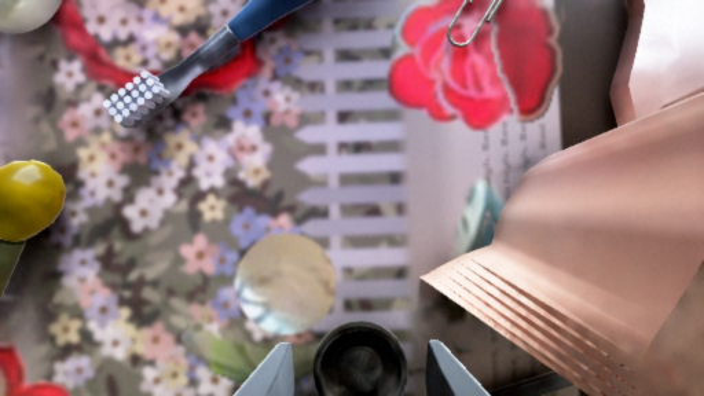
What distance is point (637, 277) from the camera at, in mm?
49 millimeters
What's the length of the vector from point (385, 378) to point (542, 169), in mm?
71 millimeters
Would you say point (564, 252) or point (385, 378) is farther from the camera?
point (385, 378)
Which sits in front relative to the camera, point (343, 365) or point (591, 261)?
point (591, 261)
